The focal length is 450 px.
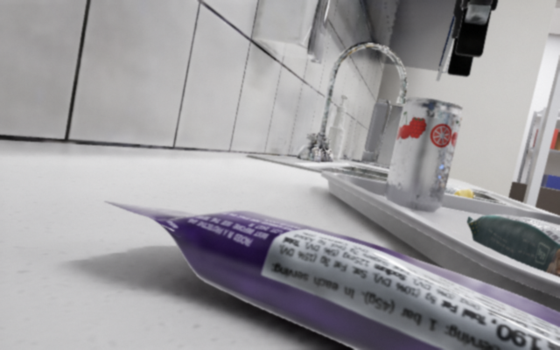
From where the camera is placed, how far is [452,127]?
0.43 meters

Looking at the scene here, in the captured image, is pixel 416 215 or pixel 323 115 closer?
pixel 416 215

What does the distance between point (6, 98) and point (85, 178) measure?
15.3 centimetres

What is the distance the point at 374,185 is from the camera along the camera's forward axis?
1.699 ft

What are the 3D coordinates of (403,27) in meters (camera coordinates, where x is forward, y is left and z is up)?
(2.008, -0.549, 0.654)

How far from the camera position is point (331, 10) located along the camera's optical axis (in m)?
1.31

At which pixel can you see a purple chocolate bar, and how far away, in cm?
(368,298), 9.9 cm

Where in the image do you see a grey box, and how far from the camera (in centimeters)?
(377,114), 222.3 centimeters

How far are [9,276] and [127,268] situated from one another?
3.1 centimetres

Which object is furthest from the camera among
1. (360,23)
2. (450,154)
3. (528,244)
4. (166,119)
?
(360,23)

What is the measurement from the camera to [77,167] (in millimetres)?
301

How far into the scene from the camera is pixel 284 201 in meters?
0.34

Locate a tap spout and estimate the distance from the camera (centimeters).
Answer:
[394, 57], 119.5 centimeters

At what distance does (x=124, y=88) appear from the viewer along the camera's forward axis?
495 millimetres

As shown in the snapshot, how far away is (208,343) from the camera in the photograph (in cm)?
9.7

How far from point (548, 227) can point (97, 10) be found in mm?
415

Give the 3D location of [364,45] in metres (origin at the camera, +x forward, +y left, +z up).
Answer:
(1.173, -0.219, 0.335)

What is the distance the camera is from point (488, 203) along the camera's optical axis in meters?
0.54
